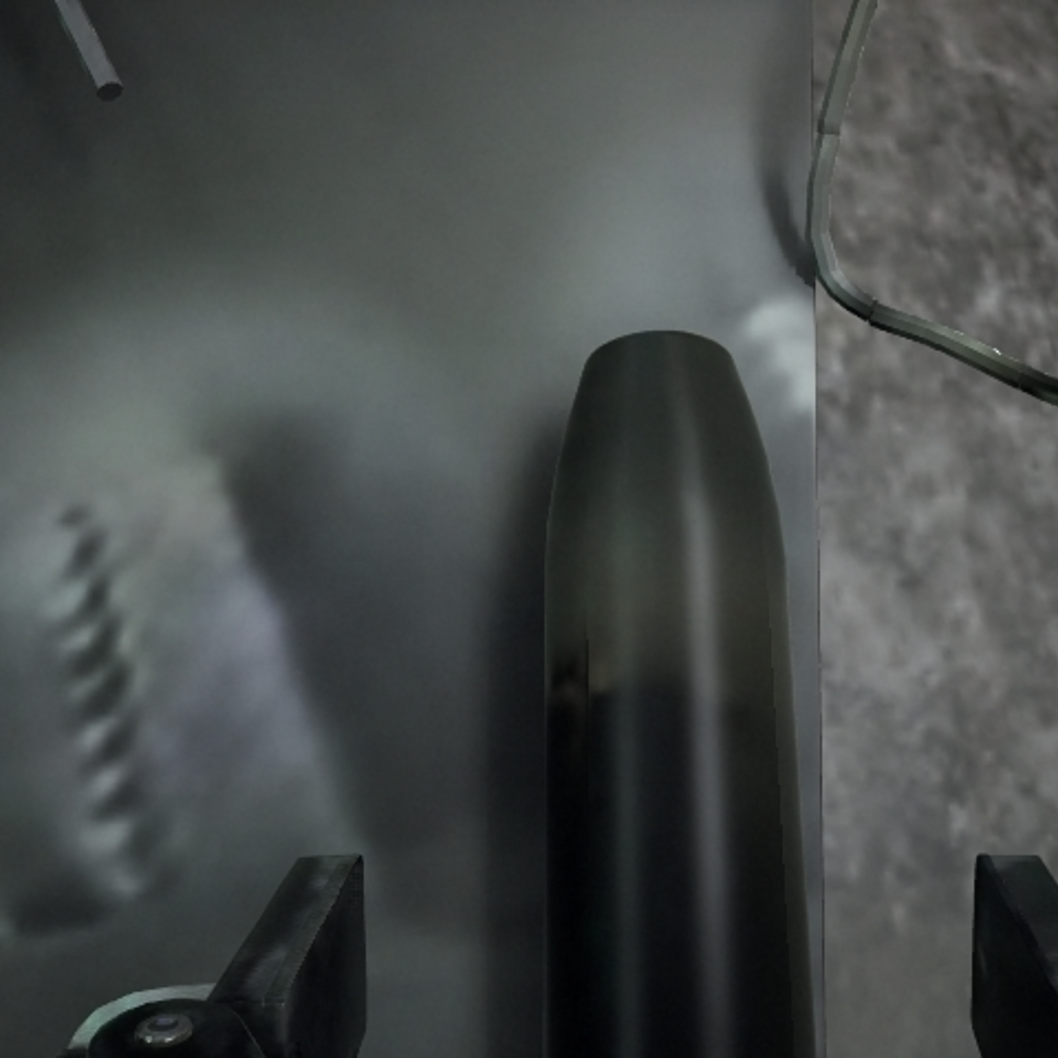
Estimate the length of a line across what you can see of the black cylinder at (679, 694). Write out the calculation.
Physical size ≈ 3.7 cm
Edges: (544, 694), (793, 694)
Size in pixels = 793 - 544 = 249 px
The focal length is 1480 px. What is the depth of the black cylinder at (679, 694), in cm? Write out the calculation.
Distance from the camera = focal length × physical size / size in pixels = 1480 × 3.7 / 249 = 22.0 cm
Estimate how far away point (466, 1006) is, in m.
0.23
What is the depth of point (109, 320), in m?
0.26
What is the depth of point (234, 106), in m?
0.28
